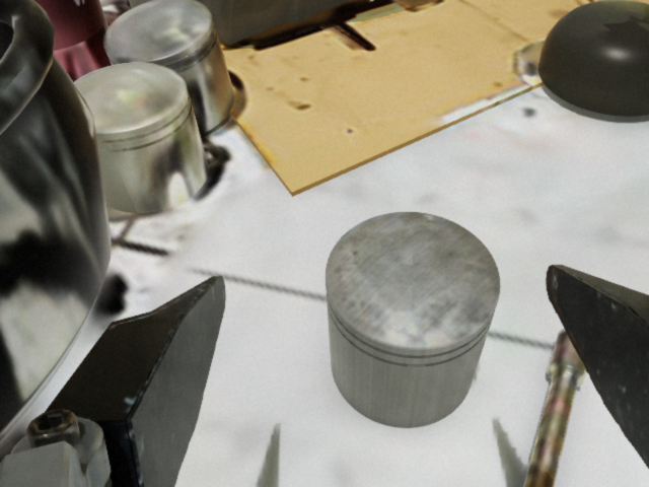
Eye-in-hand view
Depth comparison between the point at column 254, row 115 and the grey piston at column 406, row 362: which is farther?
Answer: point at column 254, row 115
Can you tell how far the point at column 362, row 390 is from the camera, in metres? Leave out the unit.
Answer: 0.193
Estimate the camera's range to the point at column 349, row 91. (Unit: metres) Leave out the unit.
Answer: 0.332
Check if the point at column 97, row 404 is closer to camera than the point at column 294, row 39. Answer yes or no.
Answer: yes
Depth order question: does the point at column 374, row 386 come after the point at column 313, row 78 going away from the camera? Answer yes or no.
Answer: no
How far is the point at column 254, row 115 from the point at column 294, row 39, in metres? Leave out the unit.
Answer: 0.081
